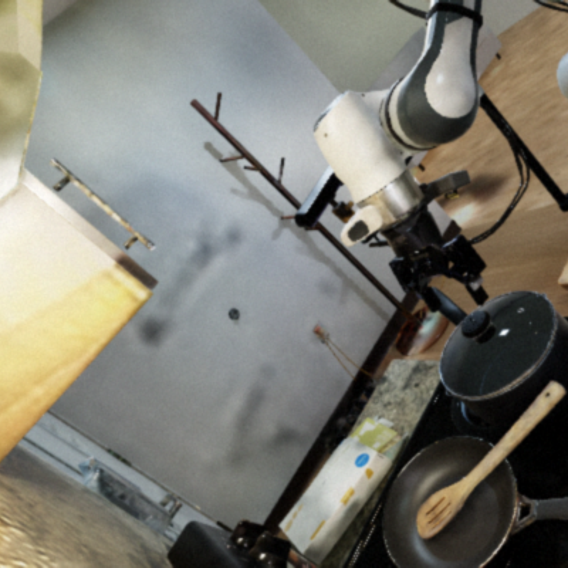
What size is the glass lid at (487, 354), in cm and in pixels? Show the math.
Physical size ≈ 20.3 cm
Opposite edges: (451, 391), (546, 296)
Size in the image = √((546 - 451)² + (391 - 296)²) = 134 px
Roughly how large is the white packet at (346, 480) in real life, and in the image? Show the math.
Physical size ≈ 30.6 cm
Opposite edges: (297, 547), (391, 421)
Size in the image = √((391 - 297)² + (547 - 421)²) = 157 px
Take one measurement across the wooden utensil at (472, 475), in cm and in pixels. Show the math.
Physical size ≈ 30.1 cm
Opposite edges: (417, 531), (562, 386)
Size in the image = √((562 - 417)² + (531 - 386)²) = 205 px
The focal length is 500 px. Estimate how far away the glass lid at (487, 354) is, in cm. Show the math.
Distance = focal length · physical size / size in the image = 500 · 20.3 / 134 = 75.7 cm
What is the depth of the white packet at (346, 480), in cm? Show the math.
Distance = focal length · physical size / size in the image = 500 · 30.6 / 157 = 97.5 cm
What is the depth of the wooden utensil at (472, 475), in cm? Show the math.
Distance = focal length · physical size / size in the image = 500 · 30.1 / 205 = 73.4 cm
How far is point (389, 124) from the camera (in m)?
0.662
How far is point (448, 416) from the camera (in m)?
0.909
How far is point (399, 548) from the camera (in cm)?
71.9
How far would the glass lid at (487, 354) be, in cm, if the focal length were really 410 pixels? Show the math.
Distance = focal length · physical size / size in the image = 410 · 20.3 / 134 = 62.1 cm
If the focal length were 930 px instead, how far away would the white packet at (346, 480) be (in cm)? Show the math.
Distance = focal length · physical size / size in the image = 930 · 30.6 / 157 = 181.3 cm
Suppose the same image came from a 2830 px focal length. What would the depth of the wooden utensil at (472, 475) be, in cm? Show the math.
Distance = focal length · physical size / size in the image = 2830 · 30.1 / 205 = 415.5 cm
